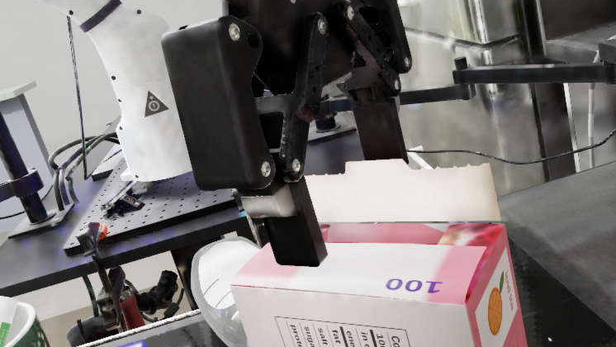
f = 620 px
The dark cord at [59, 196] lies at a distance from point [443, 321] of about 911mm.
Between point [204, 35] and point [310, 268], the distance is 132mm.
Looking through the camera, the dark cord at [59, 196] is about 1030mm away.
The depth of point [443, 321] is 247mm.
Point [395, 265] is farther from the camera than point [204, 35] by 70mm.
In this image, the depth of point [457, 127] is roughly 1729mm.
